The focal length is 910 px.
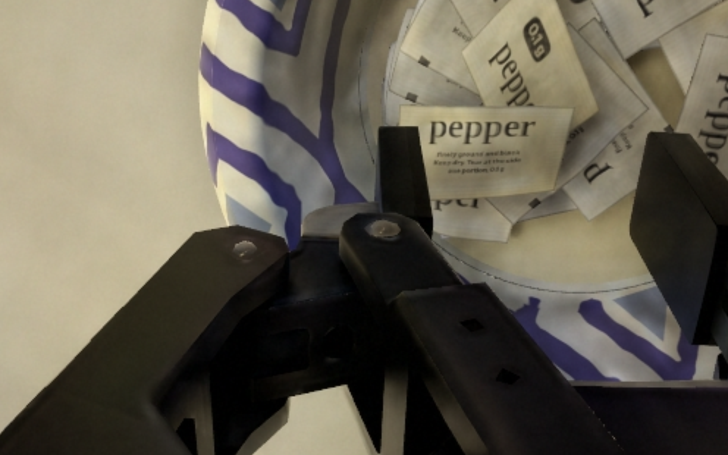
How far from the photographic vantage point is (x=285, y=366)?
0.12 meters

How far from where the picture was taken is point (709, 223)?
0.14 metres

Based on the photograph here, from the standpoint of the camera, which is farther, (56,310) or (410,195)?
(56,310)

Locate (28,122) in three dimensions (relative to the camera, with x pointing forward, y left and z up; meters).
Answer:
(0.207, 0.076, 0.024)

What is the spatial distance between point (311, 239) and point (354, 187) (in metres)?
0.07

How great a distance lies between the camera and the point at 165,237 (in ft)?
0.71

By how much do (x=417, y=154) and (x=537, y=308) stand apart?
74 millimetres

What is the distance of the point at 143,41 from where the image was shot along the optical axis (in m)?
0.20

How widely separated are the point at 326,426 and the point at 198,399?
0.14 meters

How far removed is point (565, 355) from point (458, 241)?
35mm

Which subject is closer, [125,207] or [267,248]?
[267,248]

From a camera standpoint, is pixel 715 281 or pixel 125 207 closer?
pixel 715 281

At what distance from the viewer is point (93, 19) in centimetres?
19.8

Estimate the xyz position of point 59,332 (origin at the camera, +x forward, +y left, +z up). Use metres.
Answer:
(0.228, 0.076, -0.026)

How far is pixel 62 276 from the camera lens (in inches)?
8.72

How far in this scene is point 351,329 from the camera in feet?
0.42

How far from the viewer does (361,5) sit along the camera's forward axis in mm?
187
